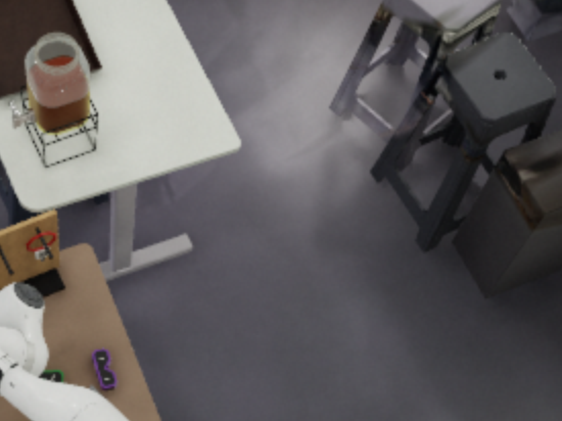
Q1. Is the distance from the camera to point (403, 17) greater than the distance to the glass drink dispenser located at (68, 86)?
A1. Yes

Q2. Is the distance from the camera to point (43, 399) greater than the distance to point (154, 352)?
A2. No

Q3. Is the distance from the camera to point (215, 131) greater than the distance to point (303, 221)?
A3. No

Q4. how far away is point (156, 377) from the camera in this shot
Give it in m. Tell me briefly.
A4. Estimated at 3.6 metres.

